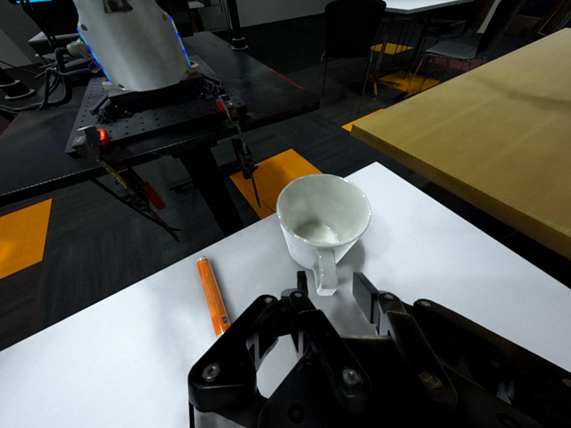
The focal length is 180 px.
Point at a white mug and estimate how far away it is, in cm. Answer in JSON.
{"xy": [330, 217], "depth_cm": 25.3}
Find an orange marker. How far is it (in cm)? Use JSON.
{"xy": [222, 319], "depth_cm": 19.3}
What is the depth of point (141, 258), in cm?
104.8
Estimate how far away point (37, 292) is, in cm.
95.9
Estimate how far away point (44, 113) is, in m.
0.40
